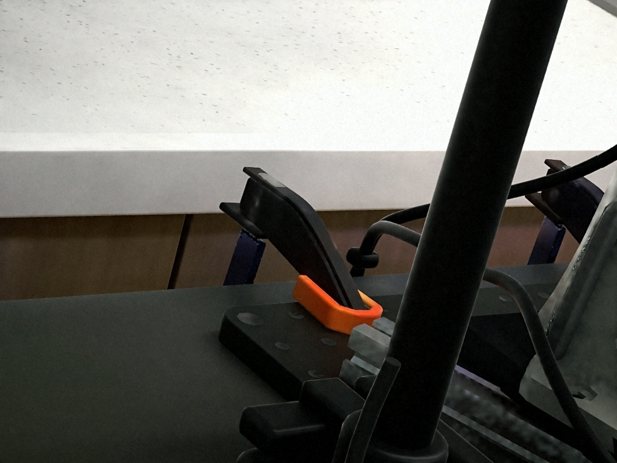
Input: What is the direct line distance between pixel x=217, y=92 and pixel x=138, y=394 (m)? Return JSON.
Output: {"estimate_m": 0.368}
Input: What's the distance from my viewpoint to pixel x=138, y=394 (m)? Return JSON.
Output: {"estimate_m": 0.958}
Input: Please tell me the depth of pixel x=217, y=92 as seen from the camera. (Unit: m) Return JSON.
Output: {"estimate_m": 1.295}
